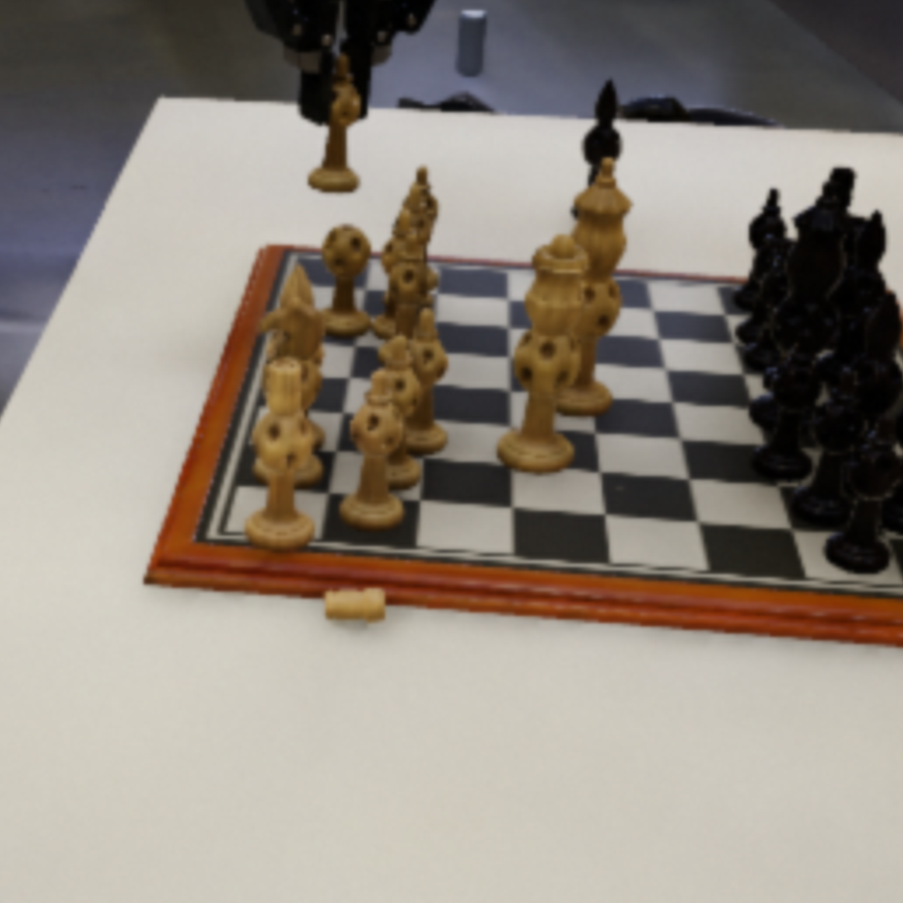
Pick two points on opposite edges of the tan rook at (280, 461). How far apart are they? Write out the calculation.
True size ≈ 7.9 cm
Edge pixels: (280, 360), (280, 553)
Size in the image = 553 - 360 = 193 px
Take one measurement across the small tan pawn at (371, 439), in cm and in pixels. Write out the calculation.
True size ≈ 6.6 cm
Edge pixels: (371, 374), (371, 532)
Size in the image = 532 - 374 = 158 px
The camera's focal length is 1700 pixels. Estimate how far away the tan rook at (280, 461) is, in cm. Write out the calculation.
Distance = focal length · true size / size in the image = 1700 · 7.9 / 193 = 69.6 cm
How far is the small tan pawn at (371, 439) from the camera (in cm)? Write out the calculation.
Distance = focal length · true size / size in the image = 1700 · 6.6 / 158 = 71.0 cm
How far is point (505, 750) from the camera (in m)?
0.598
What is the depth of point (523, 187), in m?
1.151
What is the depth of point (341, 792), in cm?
57.4
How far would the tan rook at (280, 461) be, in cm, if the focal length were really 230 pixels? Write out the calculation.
Distance = focal length · true size / size in the image = 230 · 7.9 / 193 = 9.4 cm
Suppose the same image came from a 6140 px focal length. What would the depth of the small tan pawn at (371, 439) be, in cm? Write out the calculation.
Distance = focal length · true size / size in the image = 6140 · 6.6 / 158 = 256.5 cm
